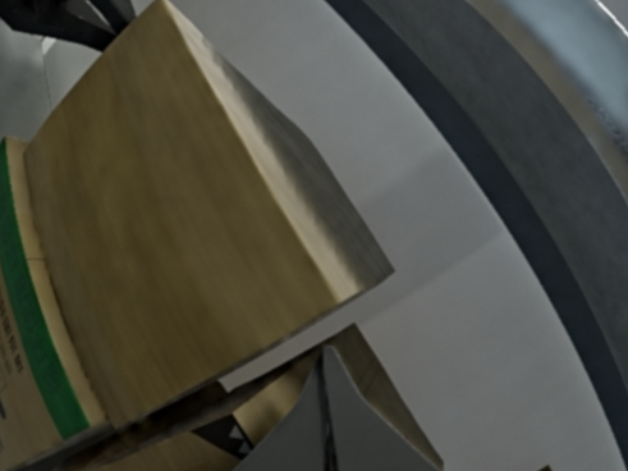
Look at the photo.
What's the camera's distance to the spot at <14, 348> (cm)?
About 11.8 cm.
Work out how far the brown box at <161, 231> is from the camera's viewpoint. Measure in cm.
About 10.3 cm.
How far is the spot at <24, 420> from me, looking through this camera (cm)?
About 11.6 cm.
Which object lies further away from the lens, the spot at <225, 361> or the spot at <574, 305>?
The spot at <574, 305>.
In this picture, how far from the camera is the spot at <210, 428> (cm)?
About 10.6 cm.
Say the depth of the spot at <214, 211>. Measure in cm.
About 9.8 cm.
